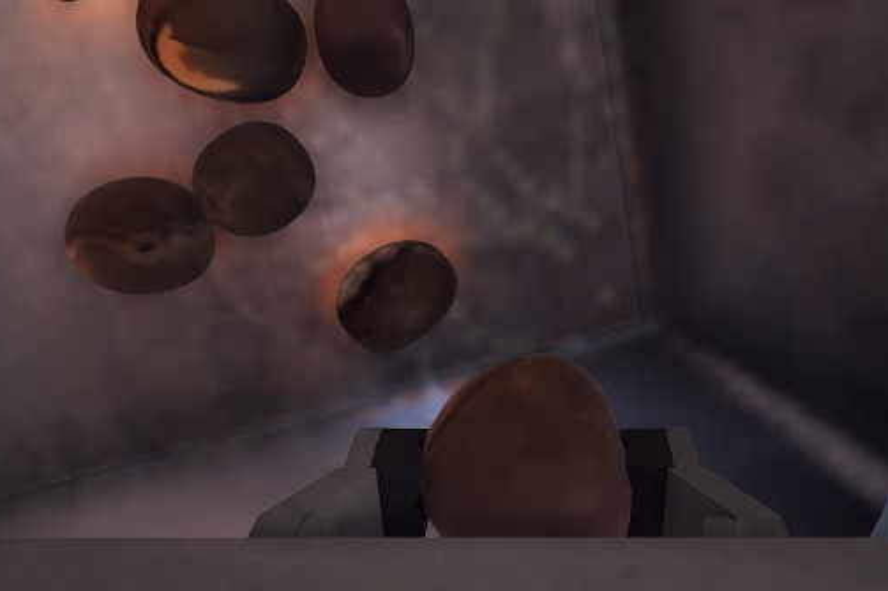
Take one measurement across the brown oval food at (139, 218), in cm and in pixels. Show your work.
Real size ≈ 4.2 cm
Opposite edges: (139, 176), (139, 294)
Apparent size = 294 - 176 = 118 px
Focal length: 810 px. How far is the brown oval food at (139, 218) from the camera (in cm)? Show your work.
Distance = focal length · real size / apparent size = 810 · 4.2 / 118 = 28.8 cm
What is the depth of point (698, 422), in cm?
31.0
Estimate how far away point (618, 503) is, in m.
0.153
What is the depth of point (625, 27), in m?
0.334
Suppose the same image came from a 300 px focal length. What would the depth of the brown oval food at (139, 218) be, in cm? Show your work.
Distance = focal length · real size / apparent size = 300 · 4.2 / 118 = 10.7 cm
